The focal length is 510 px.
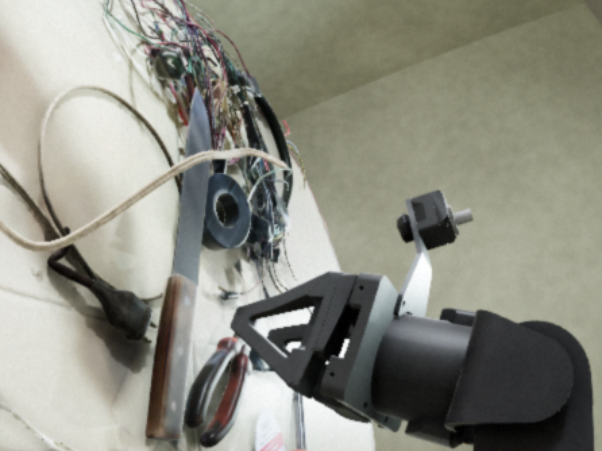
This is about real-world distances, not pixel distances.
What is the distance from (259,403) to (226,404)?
0.254ft

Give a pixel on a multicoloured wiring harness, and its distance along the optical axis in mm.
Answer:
[169, 65], 463 mm

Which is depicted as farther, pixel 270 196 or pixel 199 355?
pixel 270 196

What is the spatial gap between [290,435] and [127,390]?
24.2 centimetres

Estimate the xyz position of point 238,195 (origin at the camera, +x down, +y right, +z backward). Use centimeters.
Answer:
(-2.9, -5.9, -48.1)

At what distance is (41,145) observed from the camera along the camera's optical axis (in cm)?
29.5

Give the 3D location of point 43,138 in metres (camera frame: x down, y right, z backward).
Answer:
(-0.061, -0.167, -0.305)

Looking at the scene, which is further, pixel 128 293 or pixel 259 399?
pixel 259 399

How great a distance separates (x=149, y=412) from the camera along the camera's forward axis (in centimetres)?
31.0

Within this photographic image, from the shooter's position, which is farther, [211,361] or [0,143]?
[211,361]

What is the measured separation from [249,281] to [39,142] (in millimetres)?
267

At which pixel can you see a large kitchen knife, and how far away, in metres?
(163,365), 0.324 metres

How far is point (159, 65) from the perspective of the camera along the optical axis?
462mm

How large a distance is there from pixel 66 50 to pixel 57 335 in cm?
22.7

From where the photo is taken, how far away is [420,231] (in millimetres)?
297

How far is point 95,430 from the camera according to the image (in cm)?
26.8

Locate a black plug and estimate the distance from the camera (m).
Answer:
[132, 309], 0.312 m

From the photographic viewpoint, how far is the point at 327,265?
755 millimetres

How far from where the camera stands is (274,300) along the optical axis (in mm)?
299

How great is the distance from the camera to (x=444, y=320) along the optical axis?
0.885 feet
